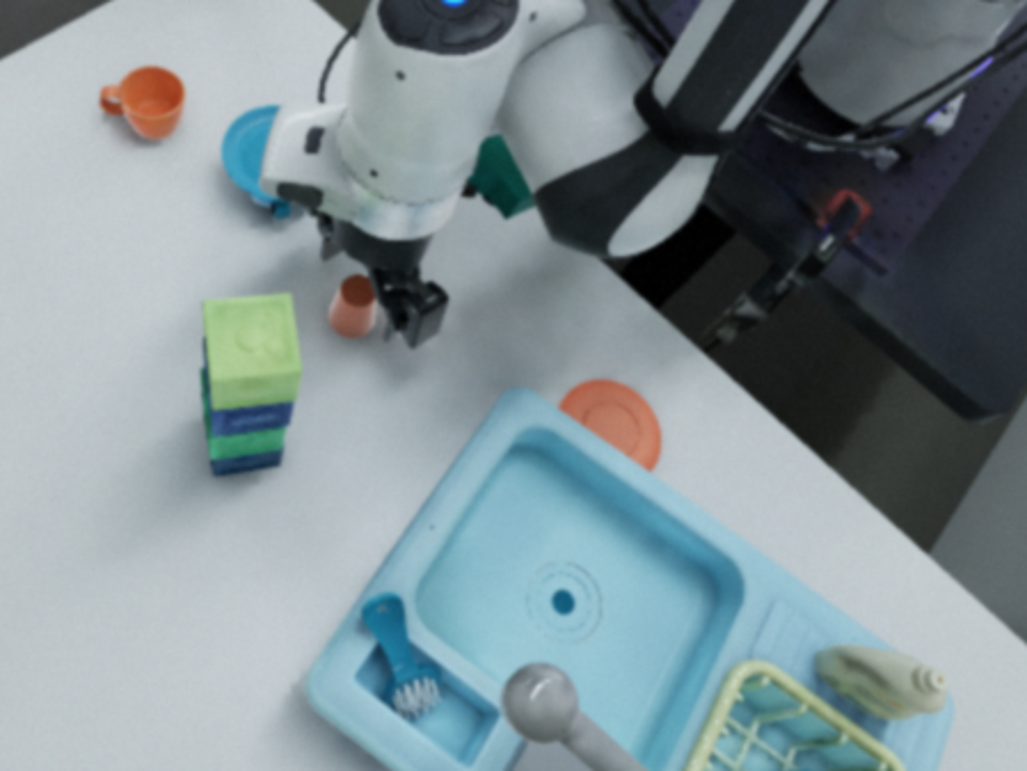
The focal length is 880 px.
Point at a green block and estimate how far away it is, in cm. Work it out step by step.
Position in the image: (234, 330)
Endpoints: (206, 355), (299, 346)
Size in pixels = √((299 − 206)² + (355 − 346)²) = 93 px
Actual size ≈ 5.5 cm
Depth = focal length × actual size / size in pixels = 880 × 5.5 / 93 = 52.0 cm
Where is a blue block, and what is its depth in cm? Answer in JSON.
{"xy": [220, 419], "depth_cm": 57.6}
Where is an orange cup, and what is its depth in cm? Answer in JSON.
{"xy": [353, 300], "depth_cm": 72.8}
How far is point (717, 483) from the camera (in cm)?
77.5
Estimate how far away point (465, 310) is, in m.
0.80
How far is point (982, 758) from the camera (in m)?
0.71
